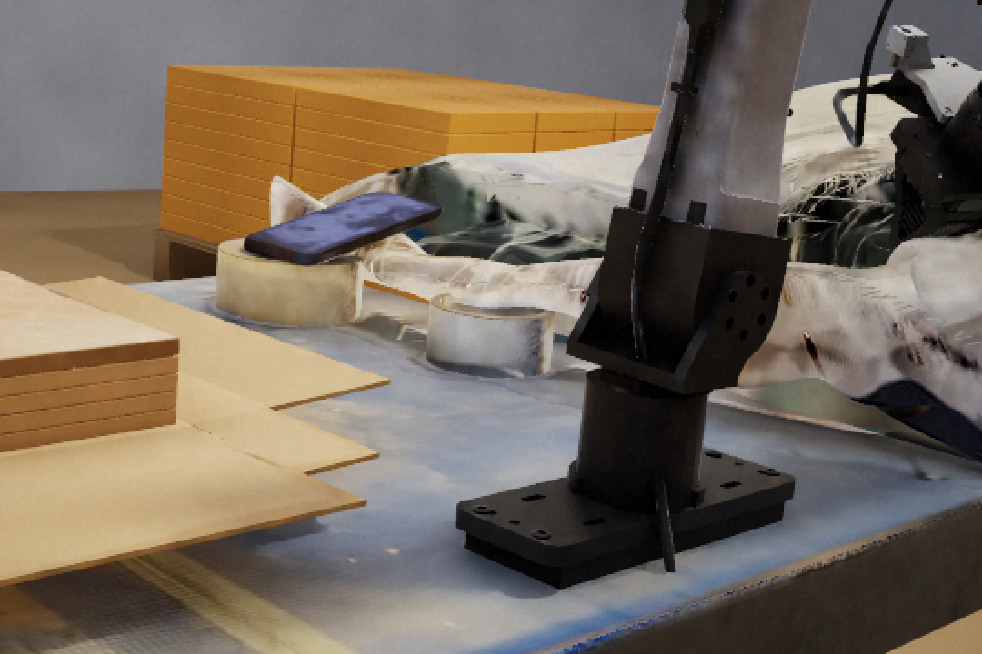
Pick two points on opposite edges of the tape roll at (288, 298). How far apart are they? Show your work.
Physical size ~ 11.4 cm
Edge pixels: (216, 275), (361, 295)
Apparent size = sqrt((361 - 216)**2 + (295 - 275)**2) = 146 px
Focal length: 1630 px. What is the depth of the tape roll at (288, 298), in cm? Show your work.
Distance = focal length * physical size / apparent size = 1630 * 11.4 / 146 = 127.3 cm
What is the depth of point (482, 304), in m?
1.16
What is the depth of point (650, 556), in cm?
79.7
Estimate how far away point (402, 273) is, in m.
1.22
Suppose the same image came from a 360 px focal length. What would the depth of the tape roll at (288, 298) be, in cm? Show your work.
Distance = focal length * physical size / apparent size = 360 * 11.4 / 146 = 28.1 cm
